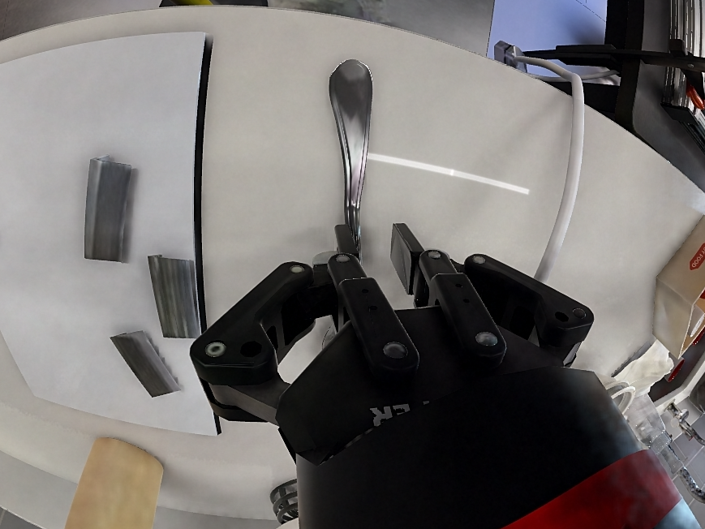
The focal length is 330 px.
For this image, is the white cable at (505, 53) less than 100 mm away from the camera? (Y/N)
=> N
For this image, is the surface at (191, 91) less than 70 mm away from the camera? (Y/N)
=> N
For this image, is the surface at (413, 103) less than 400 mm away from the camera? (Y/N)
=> Y
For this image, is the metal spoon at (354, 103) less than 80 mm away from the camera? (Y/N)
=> N
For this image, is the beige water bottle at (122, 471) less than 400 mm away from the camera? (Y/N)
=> Y
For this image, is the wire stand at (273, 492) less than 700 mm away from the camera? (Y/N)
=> Y
